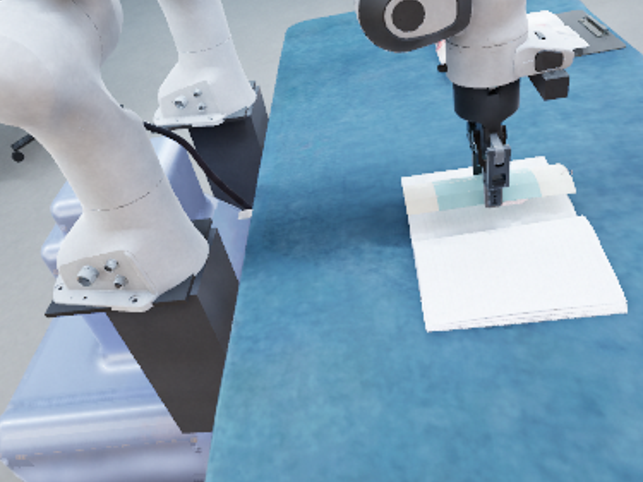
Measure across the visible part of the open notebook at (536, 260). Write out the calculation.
Actual span ≈ 21.1 cm
Endpoints: (418, 277), (603, 252)
Span in the image = √((603 − 418)² + (277 − 252)²) = 187 px
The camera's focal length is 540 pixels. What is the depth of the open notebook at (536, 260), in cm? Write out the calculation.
Depth = focal length × actual span ÷ span in the image = 540 × 21.1 ÷ 187 = 60.9 cm
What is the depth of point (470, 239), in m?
0.679
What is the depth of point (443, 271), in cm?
65.1
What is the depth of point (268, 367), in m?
0.607
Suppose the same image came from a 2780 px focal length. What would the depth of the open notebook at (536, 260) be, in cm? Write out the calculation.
Depth = focal length × actual span ÷ span in the image = 2780 × 21.1 ÷ 187 = 313.7 cm
